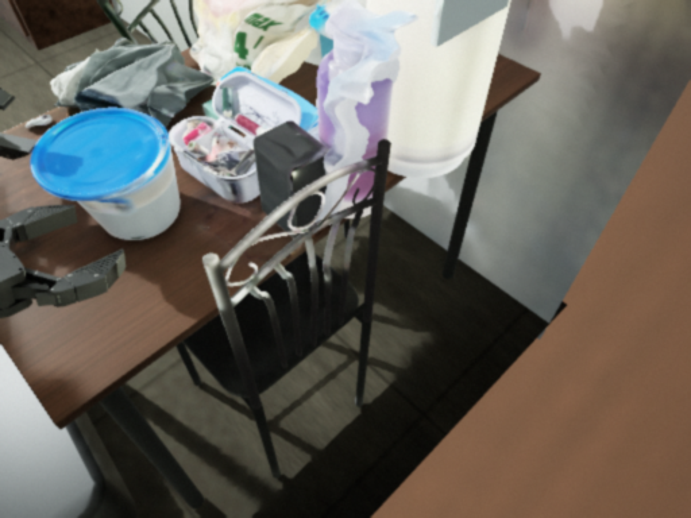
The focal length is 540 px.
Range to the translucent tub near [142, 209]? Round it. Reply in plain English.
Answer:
The range from the camera to the translucent tub near [142, 209] is 81 cm.
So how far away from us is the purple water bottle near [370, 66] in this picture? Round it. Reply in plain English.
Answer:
The purple water bottle near [370, 66] lies at roughly 67 cm from the camera.
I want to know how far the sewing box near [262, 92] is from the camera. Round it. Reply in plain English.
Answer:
The sewing box near [262, 92] appears at a camera distance of 97 cm.
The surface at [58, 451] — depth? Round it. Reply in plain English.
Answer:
Measured from the camera, the surface at [58, 451] is 109 cm away.
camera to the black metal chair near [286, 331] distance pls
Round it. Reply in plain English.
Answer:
Judging by eye, the black metal chair near [286, 331] is 106 cm from the camera.
